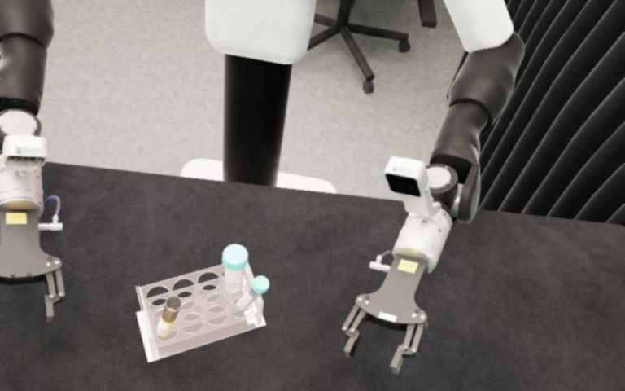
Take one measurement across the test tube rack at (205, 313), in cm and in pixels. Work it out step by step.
Real span: about 10.3 cm
Edges: (190, 272), (208, 343)
Span in the image = sqrt((208 - 190)^2 + (343 - 272)^2) = 73 px
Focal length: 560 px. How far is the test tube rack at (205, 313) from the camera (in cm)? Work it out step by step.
Depth = focal length * real span / span in the image = 560 * 10.3 / 73 = 79.0 cm
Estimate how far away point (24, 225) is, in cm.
69.8
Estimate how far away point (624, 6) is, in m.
1.24
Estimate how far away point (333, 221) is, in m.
0.94
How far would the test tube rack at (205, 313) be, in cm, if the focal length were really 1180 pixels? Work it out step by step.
Depth = focal length * real span / span in the image = 1180 * 10.3 / 73 = 166.5 cm
